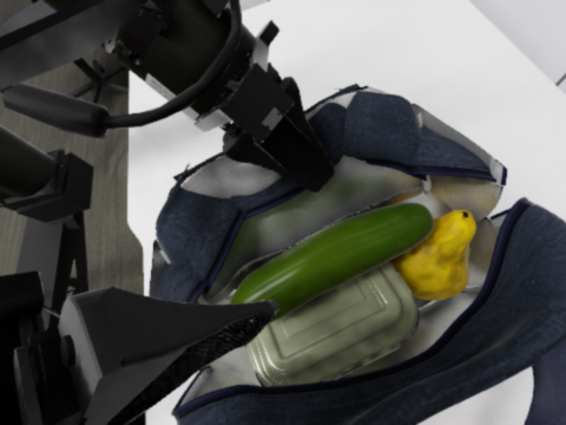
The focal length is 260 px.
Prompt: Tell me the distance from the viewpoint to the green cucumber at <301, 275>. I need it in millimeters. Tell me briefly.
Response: 182 mm, roughly.

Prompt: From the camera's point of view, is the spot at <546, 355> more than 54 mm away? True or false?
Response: true

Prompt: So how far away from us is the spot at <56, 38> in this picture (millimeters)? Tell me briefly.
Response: It's 50 mm away.

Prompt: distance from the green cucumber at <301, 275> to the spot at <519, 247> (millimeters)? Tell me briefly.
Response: Roughly 126 mm.

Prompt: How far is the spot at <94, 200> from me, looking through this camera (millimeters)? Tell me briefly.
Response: It's 1400 mm away.

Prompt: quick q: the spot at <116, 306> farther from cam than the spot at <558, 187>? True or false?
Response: false

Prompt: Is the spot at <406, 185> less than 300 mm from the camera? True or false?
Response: true

